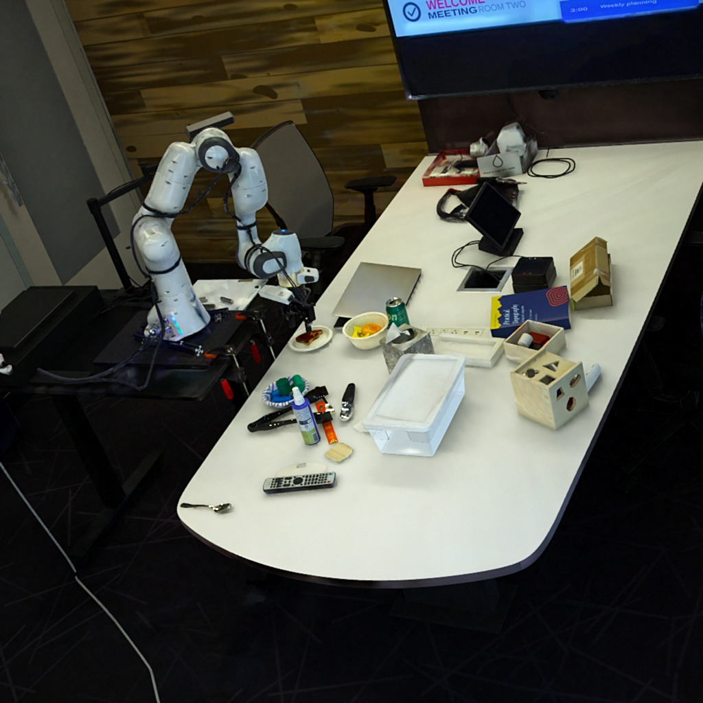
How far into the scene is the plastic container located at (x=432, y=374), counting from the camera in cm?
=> 295 centimetres
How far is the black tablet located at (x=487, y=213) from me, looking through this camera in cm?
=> 363 centimetres
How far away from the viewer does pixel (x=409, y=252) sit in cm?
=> 385 centimetres
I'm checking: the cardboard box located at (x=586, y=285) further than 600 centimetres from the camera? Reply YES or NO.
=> NO
